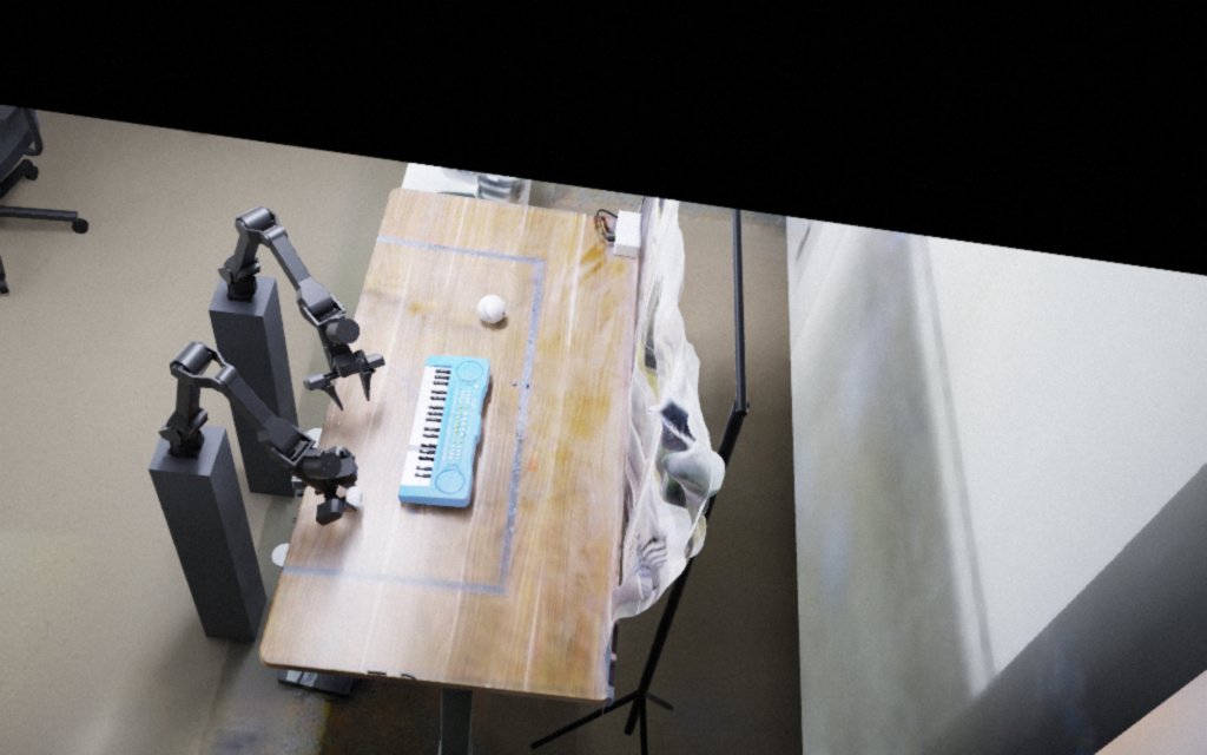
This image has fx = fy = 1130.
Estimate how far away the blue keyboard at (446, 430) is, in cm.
276.6
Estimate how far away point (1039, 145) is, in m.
1.14
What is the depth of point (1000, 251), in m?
2.43
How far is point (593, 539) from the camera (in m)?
2.64
